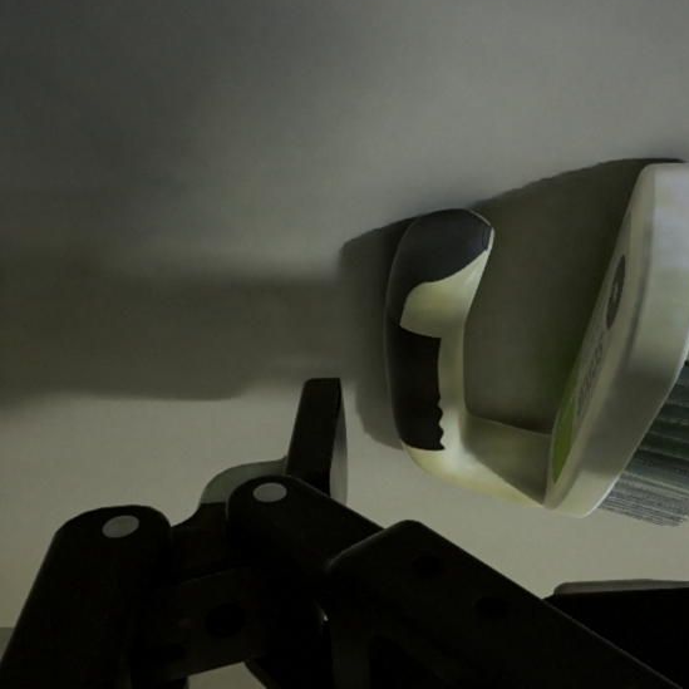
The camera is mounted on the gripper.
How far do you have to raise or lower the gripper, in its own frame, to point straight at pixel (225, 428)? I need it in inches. The gripper's vertical error to pixel (225, 428), expressed in its own frame, is 0.8 inches down.
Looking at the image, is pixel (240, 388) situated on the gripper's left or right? Relative to my fingers, pixel (240, 388) is on my left.
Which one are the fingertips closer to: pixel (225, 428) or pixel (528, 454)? Of pixel (225, 428) and pixel (528, 454), the one closer to the gripper's fingertips is pixel (528, 454).
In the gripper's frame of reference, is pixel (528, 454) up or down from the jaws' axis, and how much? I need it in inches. In the gripper's frame, the vertical correction needed to align with pixel (528, 454) is 1.0 inches down.
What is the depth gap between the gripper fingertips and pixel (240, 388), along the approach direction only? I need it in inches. Along the gripper's pointing direction, pixel (240, 388) lies ahead of the fingertips by 0.5 inches.
